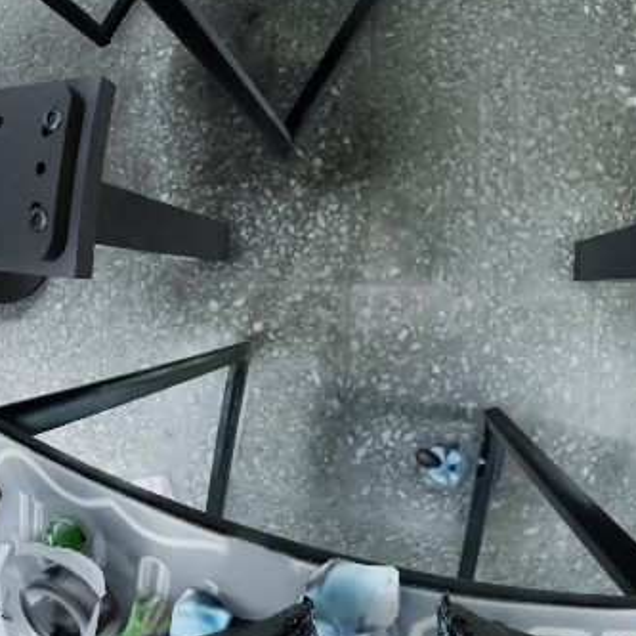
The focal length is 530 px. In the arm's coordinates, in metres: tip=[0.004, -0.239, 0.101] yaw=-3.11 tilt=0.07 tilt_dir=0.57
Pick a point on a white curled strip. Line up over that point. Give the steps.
White curled strip: pixel (67, 604)
Where the gripper would land: (379, 610)
Gap right in the image ≈ -0.120 m
Gap up in the image ≈ -0.019 m
Image right, in the arm's axes = (cos(yaw), sin(yaw)) = (cos(-3.11), sin(-3.11)) = (-1.000, -0.032)
Image up, in the arm's axes = (-sin(yaw), cos(yaw)) = (0.032, -1.000)
Move = gap right · image right + gap up · image up = -0.120 · (-1.000, -0.032) + (-0.019) · (0.032, -1.000) = (0.119, 0.023) m
Target = tip + move = (0.004, -0.239) + (0.119, 0.023) = (0.123, -0.216) m
Length of the move = √(0.119² + 0.023²) = 0.121 m
Lined up before moving (within 0.02 m)? 0.121 ≥ 0.02, so no
